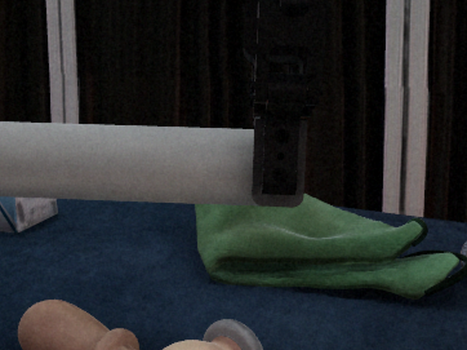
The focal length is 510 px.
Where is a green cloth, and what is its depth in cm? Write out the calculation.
Location: (345, 243)
Endpoints: (197, 234), (464, 254)
Apparent size = sqrt((464 - 197)^2 + (254 - 234)^2) = 268 px
Physical size ≈ 19.2 cm
Depth = focal length * physical size / apparent size = 510 * 19.2 / 268 = 36.5 cm
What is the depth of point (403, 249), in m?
0.341
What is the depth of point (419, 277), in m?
0.329
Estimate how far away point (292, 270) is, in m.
0.356
